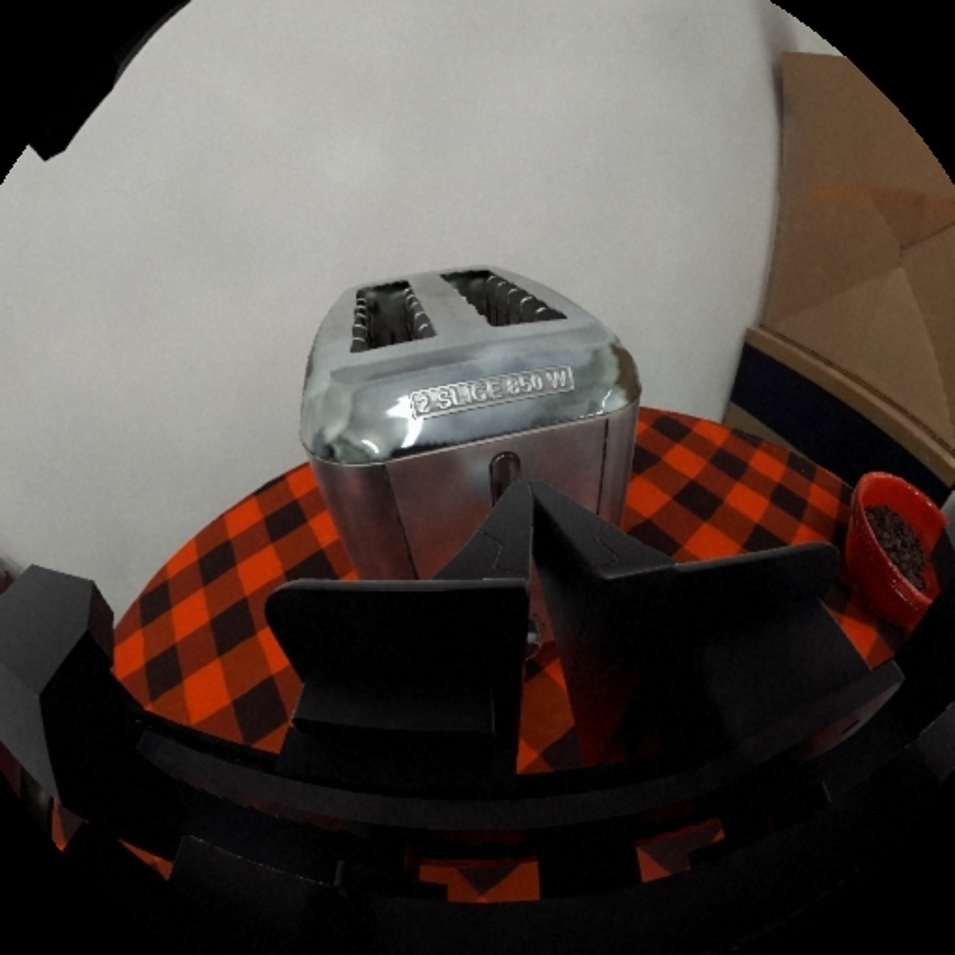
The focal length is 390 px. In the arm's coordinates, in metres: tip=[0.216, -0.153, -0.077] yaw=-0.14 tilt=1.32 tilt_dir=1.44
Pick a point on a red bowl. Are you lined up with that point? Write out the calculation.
Red bowl: pixel (886, 484)
Going straight down, the gripper lands at: (524, 542)
Error right in the picture ≈ 0.385 m
Error up in the picture ≈ 0.085 m
Picture right, in the arm's axes = (cos(yaw), sin(yaw)) = (cos(-0.14), sin(-0.14)) = (0.990, -0.140)
Picture up, in the arm's axes = (-sin(yaw), cos(yaw)) = (0.140, 0.990)
Move = error right × picture right + error up × picture up = 0.385 × (0.990, -0.140) + 0.085 × (0.140, 0.990) = (0.393, 0.030) m
Goal = tip + move = (0.216, -0.153) + (0.393, 0.030) = (0.609, -0.123) m
Distance to move = √(0.393² + 0.030²) = 0.394 m
Lined up (within 0.02 m)? 0.394 ≥ 0.02, so no
